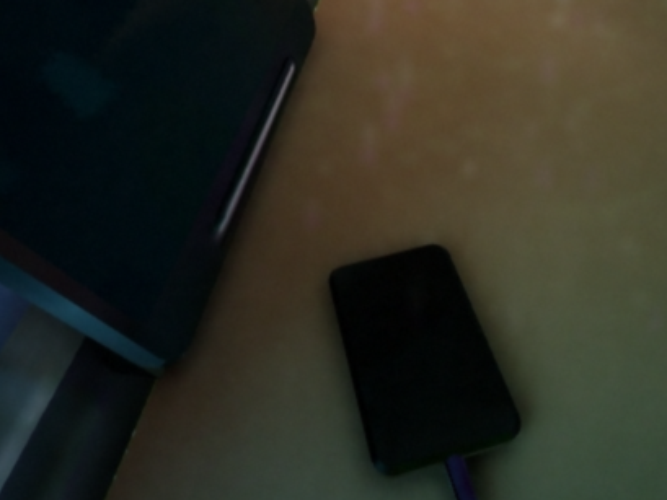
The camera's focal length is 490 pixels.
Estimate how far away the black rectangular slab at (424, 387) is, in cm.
22.3
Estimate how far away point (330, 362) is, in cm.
24.1
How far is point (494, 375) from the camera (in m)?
0.22
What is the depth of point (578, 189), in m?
0.30
